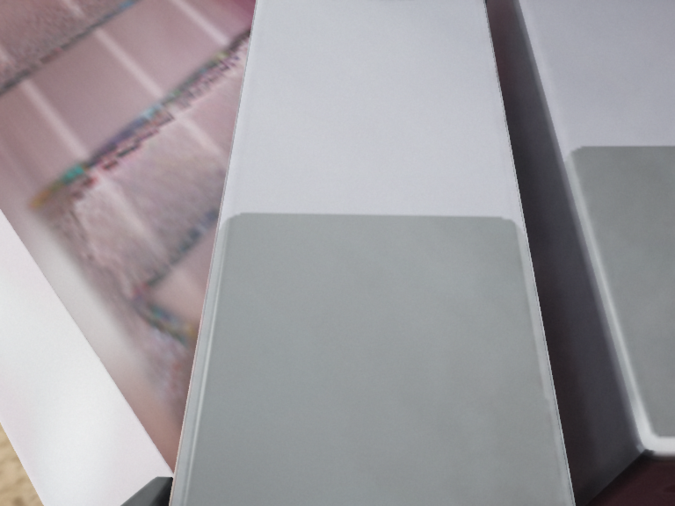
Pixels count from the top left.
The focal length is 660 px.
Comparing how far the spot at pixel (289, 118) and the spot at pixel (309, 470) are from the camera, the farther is the spot at pixel (289, 118).
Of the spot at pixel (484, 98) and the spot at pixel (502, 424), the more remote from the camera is the spot at pixel (484, 98).
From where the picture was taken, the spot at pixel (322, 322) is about 0.095 meters away.
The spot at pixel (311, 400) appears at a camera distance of 0.088 meters.
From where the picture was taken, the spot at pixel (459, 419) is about 0.086 meters away.
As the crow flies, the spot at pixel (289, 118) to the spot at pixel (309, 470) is 0.065 meters.
